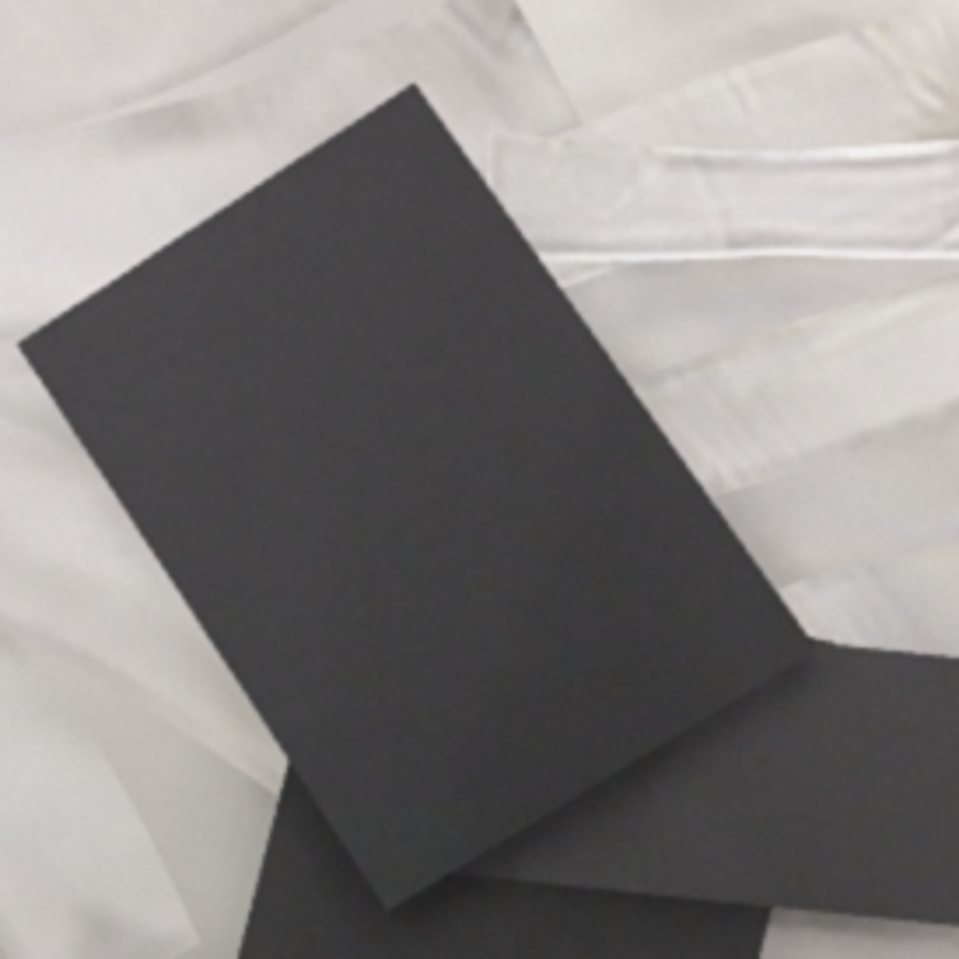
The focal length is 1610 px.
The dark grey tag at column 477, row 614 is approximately 0.070 m in width.
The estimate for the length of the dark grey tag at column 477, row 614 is 0.098 m.
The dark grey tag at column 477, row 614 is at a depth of 0.227 m.
